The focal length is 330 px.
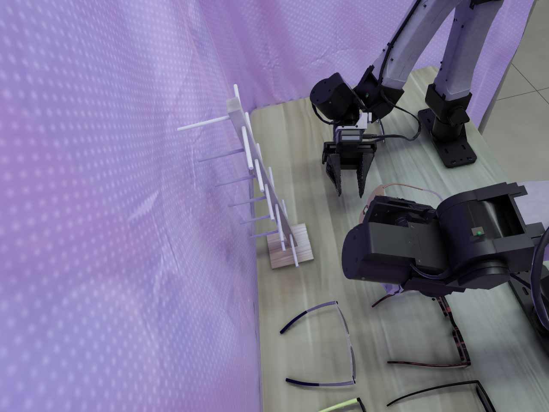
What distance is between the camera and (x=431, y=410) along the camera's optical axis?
540 mm

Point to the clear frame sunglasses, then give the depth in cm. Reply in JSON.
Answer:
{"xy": [341, 315], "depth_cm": 61.2}

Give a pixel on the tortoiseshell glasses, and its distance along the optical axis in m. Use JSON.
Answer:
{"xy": [456, 331], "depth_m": 0.564}

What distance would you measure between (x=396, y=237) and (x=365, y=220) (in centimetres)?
11.9

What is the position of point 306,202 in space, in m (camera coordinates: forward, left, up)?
(0.816, -0.078, 0.008)

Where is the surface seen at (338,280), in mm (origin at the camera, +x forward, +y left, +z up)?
(692, -134, -156)

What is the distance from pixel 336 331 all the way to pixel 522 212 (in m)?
0.43

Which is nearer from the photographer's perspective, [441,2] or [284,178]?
[441,2]

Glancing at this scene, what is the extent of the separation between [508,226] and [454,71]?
46.8 cm

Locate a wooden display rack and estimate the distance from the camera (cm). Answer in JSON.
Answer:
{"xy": [298, 249], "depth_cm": 74.1}

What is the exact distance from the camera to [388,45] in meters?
0.59

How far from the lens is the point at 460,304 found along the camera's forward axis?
61.6cm

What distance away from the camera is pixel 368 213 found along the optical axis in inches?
17.75

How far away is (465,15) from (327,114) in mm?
281

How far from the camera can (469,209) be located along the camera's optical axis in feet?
1.02

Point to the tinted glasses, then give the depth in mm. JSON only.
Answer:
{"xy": [378, 190], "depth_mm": 537}

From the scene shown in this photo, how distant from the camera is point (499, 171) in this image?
0.75 meters

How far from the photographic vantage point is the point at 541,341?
55.3 cm

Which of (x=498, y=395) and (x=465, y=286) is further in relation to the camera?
(x=498, y=395)

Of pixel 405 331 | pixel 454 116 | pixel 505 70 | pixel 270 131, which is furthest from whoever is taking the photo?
pixel 505 70

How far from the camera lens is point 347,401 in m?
0.54

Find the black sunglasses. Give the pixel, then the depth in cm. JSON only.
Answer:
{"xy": [486, 401], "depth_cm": 51.9}
